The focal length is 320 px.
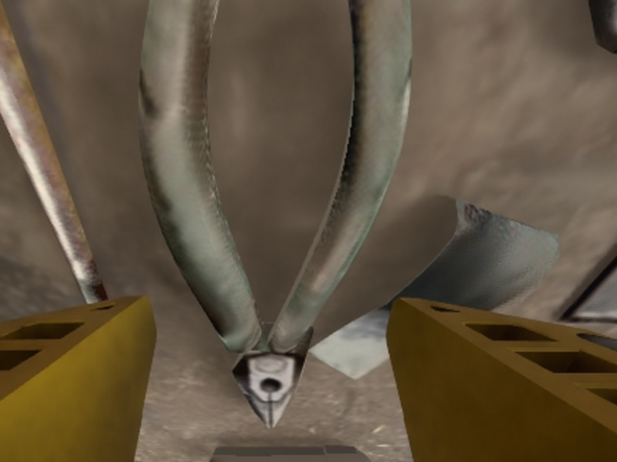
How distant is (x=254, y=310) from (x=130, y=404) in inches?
1.85

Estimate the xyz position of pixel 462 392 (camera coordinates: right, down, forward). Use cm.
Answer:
(2.5, 2.7, 5.5)

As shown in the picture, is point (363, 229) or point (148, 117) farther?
point (363, 229)

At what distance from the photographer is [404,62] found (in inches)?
2.45

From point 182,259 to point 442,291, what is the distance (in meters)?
0.077

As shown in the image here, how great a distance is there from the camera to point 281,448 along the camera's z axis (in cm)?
17.6

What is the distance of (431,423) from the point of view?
2.50 inches

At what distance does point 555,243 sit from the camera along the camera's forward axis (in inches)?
4.01

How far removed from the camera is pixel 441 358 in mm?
62

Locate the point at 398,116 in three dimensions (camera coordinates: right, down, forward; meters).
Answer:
(0.016, -0.020, 0.066)

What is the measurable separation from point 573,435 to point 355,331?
8.7 centimetres

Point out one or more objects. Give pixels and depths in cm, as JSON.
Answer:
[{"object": "screwdriver", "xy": [2, 79], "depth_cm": 5.9}, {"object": "pliers", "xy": [180, 182], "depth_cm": 6.6}]

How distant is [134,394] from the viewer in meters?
0.063

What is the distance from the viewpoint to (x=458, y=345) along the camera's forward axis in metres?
0.057

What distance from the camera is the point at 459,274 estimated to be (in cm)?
9.8

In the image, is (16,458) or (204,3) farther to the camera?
(204,3)

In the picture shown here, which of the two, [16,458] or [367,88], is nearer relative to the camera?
[16,458]
